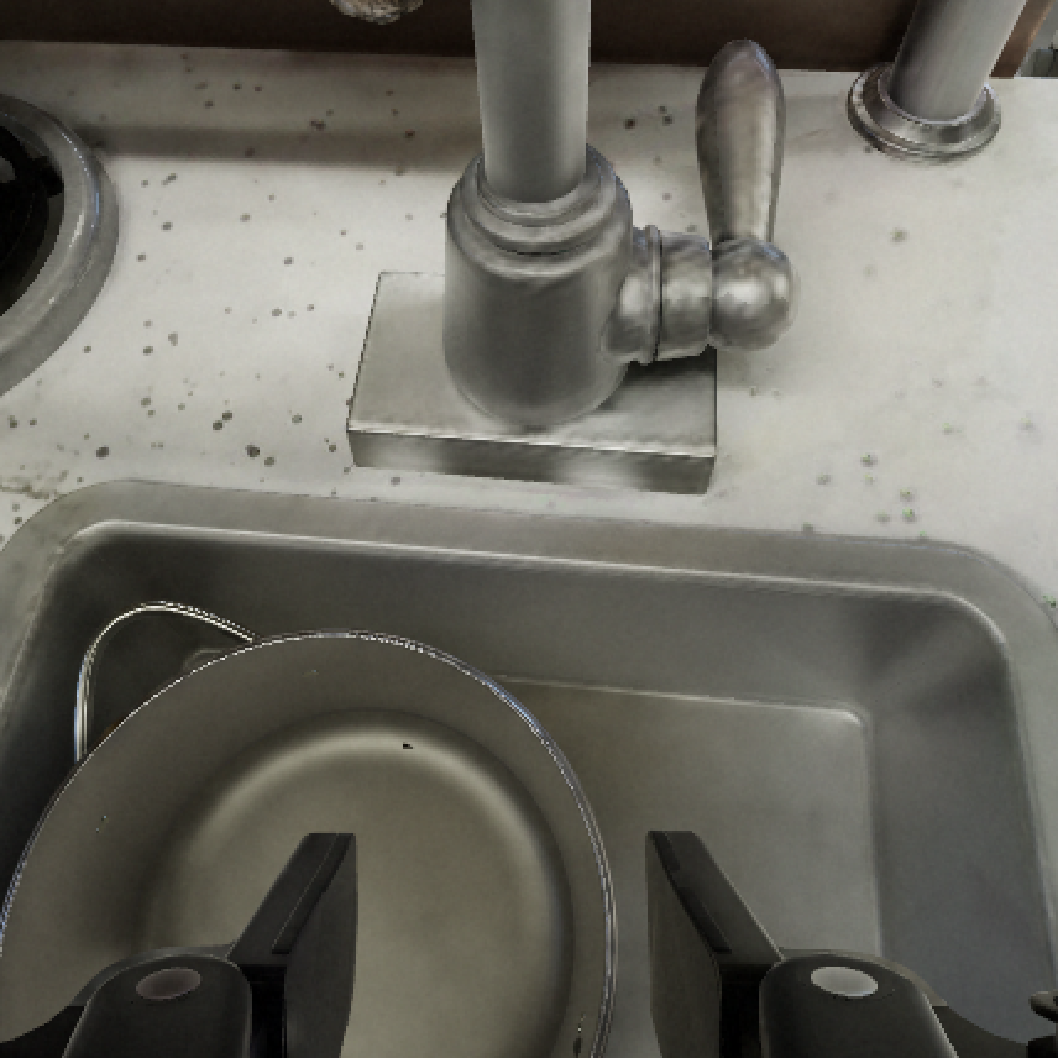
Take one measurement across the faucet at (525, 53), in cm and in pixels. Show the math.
Physical size ≈ 1.8 cm
Edge pixels: (475, 53), (588, 53)
Size in pixels = 588 - 475 = 113 px
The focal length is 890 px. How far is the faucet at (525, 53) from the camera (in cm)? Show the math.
Distance = focal length × physical size / size in pixels = 890 × 1.8 / 113 = 14.2 cm
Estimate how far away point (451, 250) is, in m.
0.181
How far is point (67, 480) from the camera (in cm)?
23.3
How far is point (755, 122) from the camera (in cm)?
20.0
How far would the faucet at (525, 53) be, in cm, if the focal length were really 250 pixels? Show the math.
Distance = focal length × physical size / size in pixels = 250 × 1.8 / 113 = 4.0 cm
